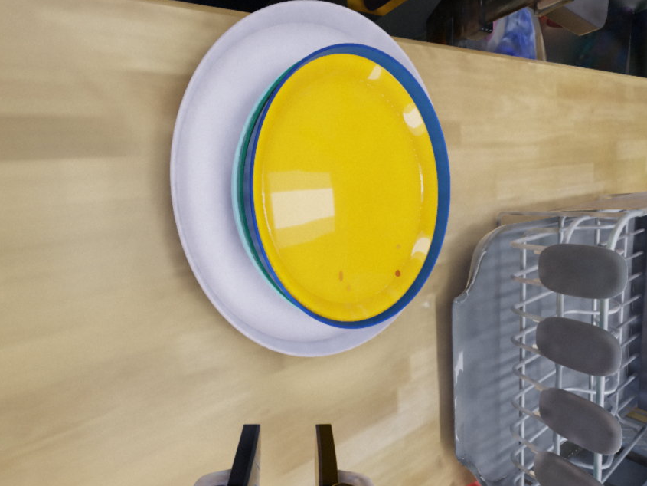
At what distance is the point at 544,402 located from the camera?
0.320m

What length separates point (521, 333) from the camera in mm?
361

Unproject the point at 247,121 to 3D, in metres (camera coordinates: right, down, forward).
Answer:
(-0.045, -0.071, 0.217)

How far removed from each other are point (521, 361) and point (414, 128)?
24.8cm

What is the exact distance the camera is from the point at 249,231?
211 mm

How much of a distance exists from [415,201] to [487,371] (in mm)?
211

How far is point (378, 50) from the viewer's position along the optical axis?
248 millimetres

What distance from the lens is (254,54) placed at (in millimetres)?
236

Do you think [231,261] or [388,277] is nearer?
[231,261]

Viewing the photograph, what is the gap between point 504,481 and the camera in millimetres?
422

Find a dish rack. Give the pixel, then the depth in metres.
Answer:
[512,373], 0.416 metres

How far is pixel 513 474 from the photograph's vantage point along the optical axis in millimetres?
435

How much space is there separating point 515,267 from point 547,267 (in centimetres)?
10.2

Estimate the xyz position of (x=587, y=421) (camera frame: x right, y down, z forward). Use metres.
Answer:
(0.201, 0.137, 0.290)

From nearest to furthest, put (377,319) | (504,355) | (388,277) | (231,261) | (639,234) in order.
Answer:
(231,261) < (377,319) < (388,277) < (504,355) < (639,234)

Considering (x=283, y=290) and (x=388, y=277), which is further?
(x=388, y=277)

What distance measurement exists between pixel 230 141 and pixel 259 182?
0.043m

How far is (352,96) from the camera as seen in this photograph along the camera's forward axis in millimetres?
256

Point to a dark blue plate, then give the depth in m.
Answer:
[442, 152], 0.304 m
